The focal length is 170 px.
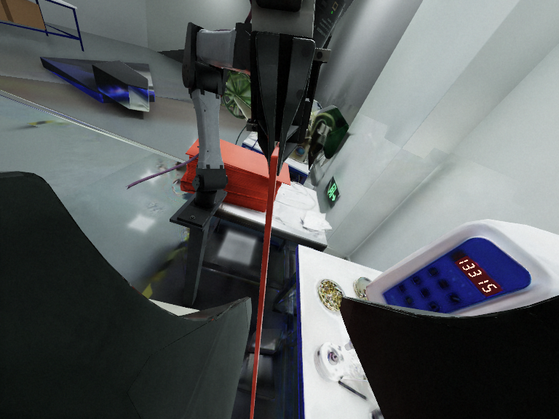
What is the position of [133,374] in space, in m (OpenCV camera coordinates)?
(-0.021, 0.024, 0.025)

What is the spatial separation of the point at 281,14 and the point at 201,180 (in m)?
0.409

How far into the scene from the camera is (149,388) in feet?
0.091

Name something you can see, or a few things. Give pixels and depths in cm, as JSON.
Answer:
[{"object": "crumpled white paper", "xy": [320, 220], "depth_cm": 89.1}, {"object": "red board", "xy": [265, 247], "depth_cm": 11.9}]

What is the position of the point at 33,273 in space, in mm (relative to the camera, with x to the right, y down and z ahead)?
(-21, 6, 15)

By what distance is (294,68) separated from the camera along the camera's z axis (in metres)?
0.162

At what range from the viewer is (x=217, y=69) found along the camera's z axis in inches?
18.37

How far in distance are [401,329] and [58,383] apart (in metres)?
0.079

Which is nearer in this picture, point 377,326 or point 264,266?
point 377,326

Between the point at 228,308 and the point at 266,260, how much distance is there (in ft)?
0.185

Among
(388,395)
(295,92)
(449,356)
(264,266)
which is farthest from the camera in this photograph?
(295,92)

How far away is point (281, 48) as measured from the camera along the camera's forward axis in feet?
0.540

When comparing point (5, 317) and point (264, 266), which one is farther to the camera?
point (264, 266)

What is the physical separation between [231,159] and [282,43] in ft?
1.938

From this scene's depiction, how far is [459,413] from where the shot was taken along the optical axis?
0.135ft

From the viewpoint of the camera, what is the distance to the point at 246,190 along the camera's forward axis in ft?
2.433

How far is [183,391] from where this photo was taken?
0.037m

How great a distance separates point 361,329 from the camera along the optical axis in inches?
3.33
